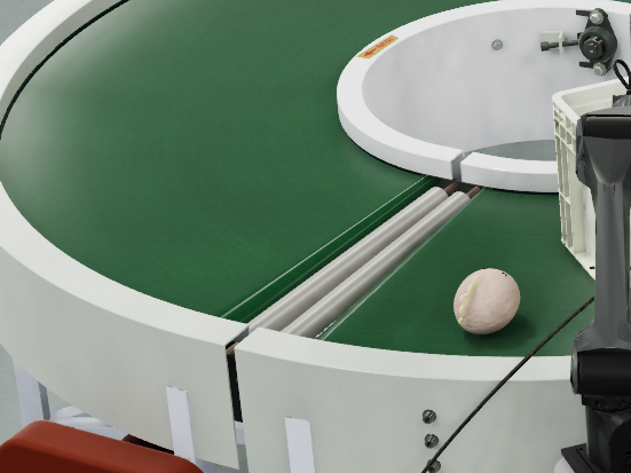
Can you estimate how wide the pale pink plush toy at pixel (482, 300) actually is?
A: 0.04 m
B: 0.09 m
B
From the pale pink plush toy at pixel (482, 300), how far is the white round ring at pixel (451, 80)?
A: 0.97 m
B: 1.94 m
A
Which is more close to camera, the white round ring at pixel (451, 80) or the pale pink plush toy at pixel (482, 300)?
A: the white round ring
B: the pale pink plush toy
B
